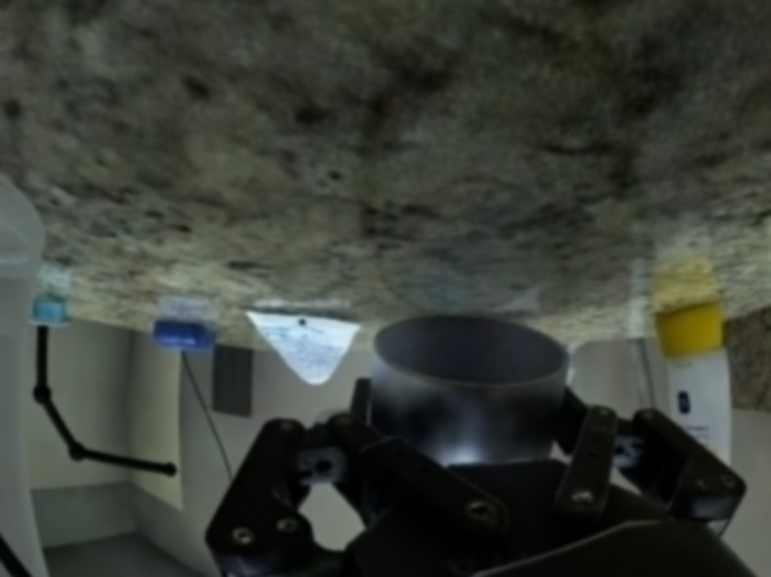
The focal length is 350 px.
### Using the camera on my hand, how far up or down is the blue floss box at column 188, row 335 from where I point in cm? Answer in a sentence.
The TCP, moving up or down in the tool frame to center on the blue floss box at column 188, row 335, needs to go 1.0 centimeters up.

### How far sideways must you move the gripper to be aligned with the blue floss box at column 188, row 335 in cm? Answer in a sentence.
To line the gripper up with the blue floss box at column 188, row 335, it needs to move 17.1 centimeters to the left.

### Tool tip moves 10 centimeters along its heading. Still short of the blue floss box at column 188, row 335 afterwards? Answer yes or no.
no

